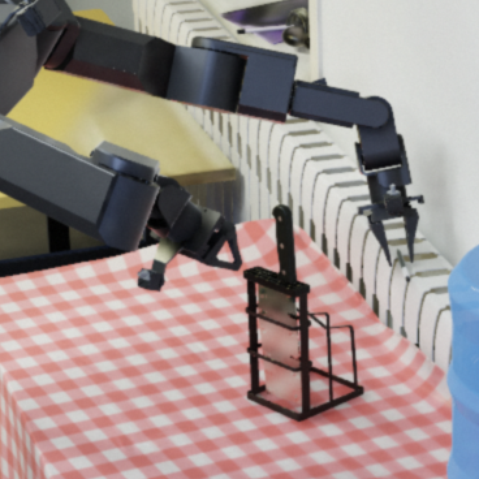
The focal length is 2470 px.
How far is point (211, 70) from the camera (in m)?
3.782
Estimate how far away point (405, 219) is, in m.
3.834
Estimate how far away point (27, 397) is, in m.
3.752
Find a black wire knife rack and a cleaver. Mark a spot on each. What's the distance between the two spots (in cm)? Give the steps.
Black wire knife rack: pixel (266, 281), depth ≈ 359.9 cm
Cleaver: pixel (285, 251), depth ≈ 356.2 cm
Offset in the image plane ≈ 5.0 cm
Depth offset = 359.9 - 356.2 = 3.7 cm
Total distance = √(offset in the image plane² + depth offset²) = √(5.0² + 3.7²) = 6.2 cm
